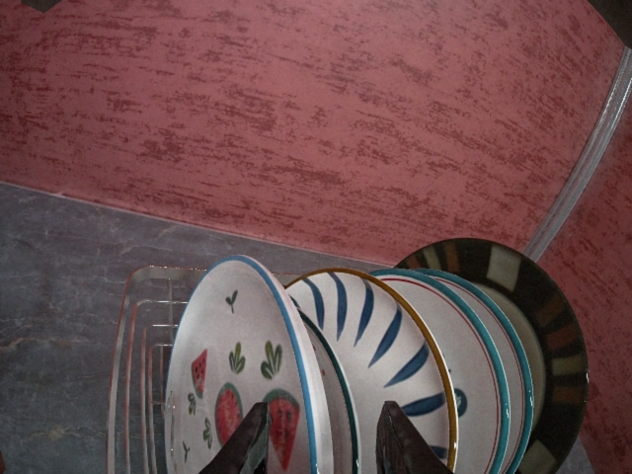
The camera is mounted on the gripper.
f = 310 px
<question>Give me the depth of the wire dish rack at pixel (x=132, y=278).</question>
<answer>Roughly 214 mm.</answer>
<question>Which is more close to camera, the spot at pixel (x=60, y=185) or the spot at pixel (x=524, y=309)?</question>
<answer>The spot at pixel (x=524, y=309).</answer>
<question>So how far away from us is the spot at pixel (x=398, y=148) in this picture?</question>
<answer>Roughly 445 mm.</answer>
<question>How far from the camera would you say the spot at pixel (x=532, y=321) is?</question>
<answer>Roughly 163 mm.</answer>
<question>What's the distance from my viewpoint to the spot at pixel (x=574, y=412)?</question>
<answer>Roughly 114 mm.</answer>
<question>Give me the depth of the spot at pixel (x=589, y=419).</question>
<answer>Roughly 356 mm.</answer>
